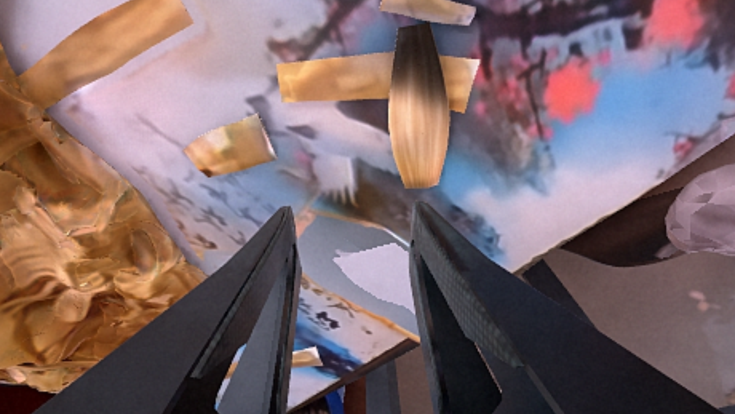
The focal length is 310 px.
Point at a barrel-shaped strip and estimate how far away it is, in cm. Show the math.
Location: (430, 128)
Edges: (418, 24), (418, 188)
Size in the image = 188 − 24 = 164 px
Physical size ≈ 9.1 cm
Depth = focal length × physical size / size in the image = 310 × 9.1 / 164 = 17.2 cm
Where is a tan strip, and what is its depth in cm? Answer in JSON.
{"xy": [138, 26], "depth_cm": 15.3}
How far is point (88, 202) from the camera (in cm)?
18.1
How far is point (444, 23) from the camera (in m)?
0.147
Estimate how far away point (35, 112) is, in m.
0.171
